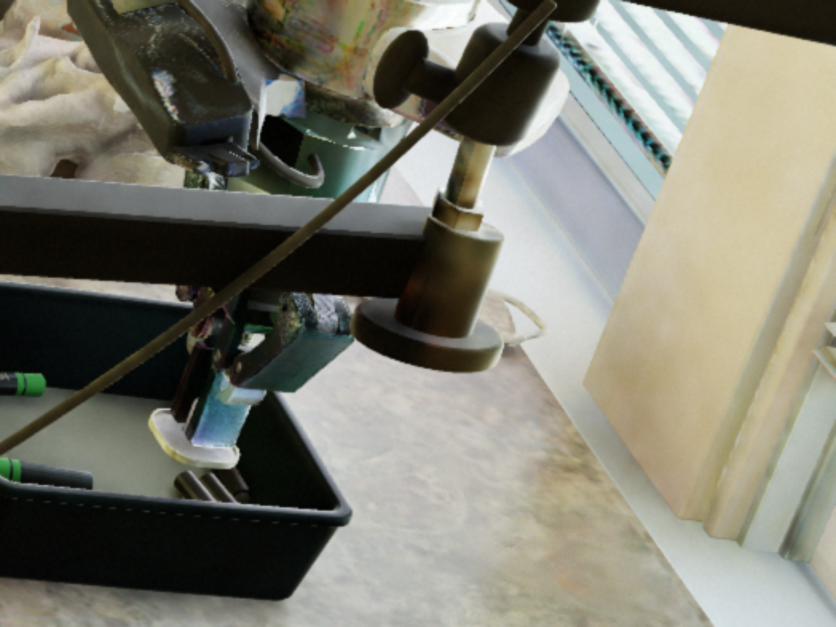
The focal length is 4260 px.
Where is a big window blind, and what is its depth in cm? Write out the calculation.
Position in the image: (635, 112)
Opposite edges: (603, 104), (657, 60)
Apparent size = √((657 - 603)² + (104 - 60)²) = 70 px
Physical size ≈ 3.8 cm
Distance from the camera = focal length × physical size / apparent size = 4260 × 3.8 / 70 = 231.3 cm
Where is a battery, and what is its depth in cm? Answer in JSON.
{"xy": [15, 382], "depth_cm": 187.5}
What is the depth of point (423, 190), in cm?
236.0
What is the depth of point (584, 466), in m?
2.022
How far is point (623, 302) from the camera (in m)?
2.180
